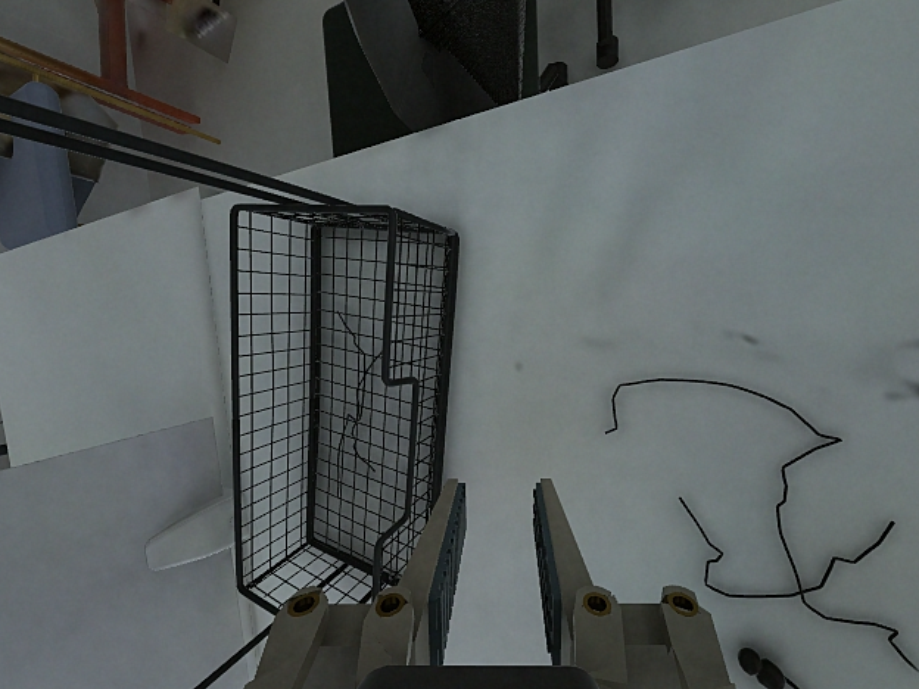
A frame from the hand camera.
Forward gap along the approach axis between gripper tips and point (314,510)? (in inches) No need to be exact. Approximately 5 inches.
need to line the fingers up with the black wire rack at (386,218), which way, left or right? Easy: left.
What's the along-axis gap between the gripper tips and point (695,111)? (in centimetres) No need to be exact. Approx. 4 centimetres.
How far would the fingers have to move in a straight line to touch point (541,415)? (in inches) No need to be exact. The gap is 3 inches.
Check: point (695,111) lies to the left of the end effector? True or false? False
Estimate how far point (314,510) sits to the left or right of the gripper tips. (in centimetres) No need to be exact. My estimate is 15 centimetres to the left.
